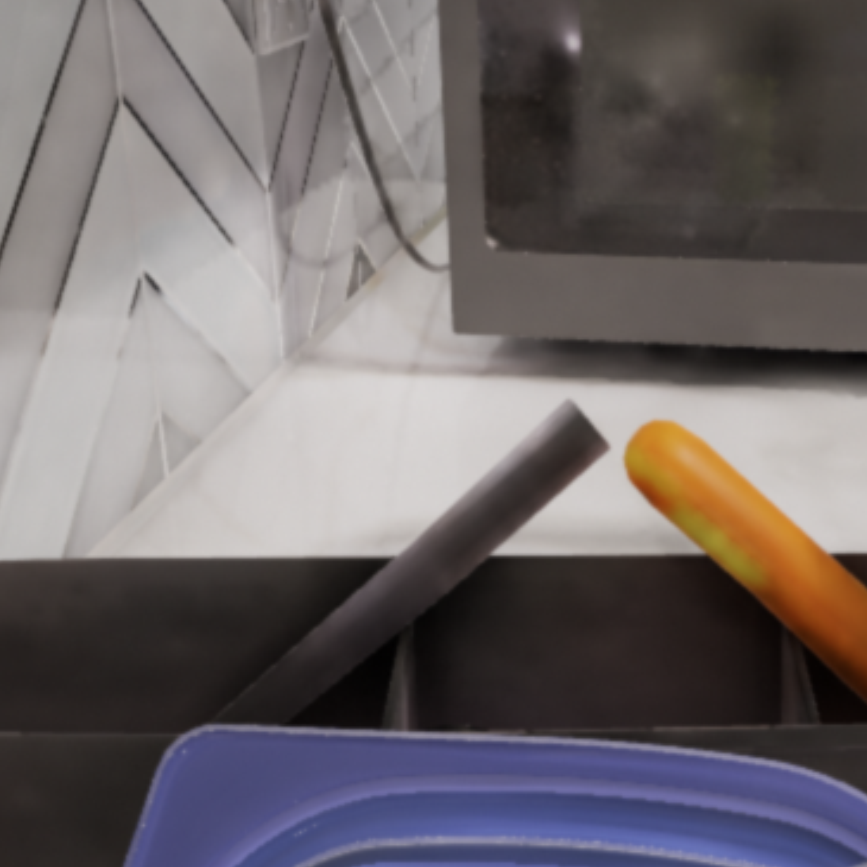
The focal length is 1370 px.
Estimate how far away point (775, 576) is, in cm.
24.9
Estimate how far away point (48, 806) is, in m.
0.219
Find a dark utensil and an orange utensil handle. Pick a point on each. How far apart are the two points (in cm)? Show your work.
Dark utensil: pixel (276, 692), depth ≈ 25.8 cm
Orange utensil handle: pixel (739, 507), depth ≈ 24.9 cm
Gap across the image ≈ 9.4 cm
Depth gap = 25.8 − 24.9 = 0.9 cm
Straight-line distance = √(gap across the image² + depth gap²) = √(9.4² + 0.9²) = 9.4 cm
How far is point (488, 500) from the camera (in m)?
0.258
